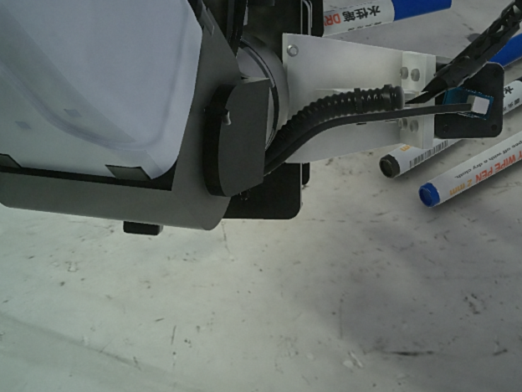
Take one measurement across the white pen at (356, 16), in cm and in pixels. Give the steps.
Actual size ≈ 1.3 cm
Endpoints: (354, 5), (359, 29)
Size in the image = √((359 - 354)² + (29 - 5)²) = 25 px
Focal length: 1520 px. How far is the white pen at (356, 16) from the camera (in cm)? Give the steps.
Distance = focal length × actual size / size in the image = 1520 × 1.3 / 25 = 79.0 cm
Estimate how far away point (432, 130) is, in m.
0.62
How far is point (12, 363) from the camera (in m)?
0.71
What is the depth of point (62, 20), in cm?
35.9
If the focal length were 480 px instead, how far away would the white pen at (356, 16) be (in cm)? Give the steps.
Distance = focal length × actual size / size in the image = 480 × 1.3 / 25 = 25.0 cm
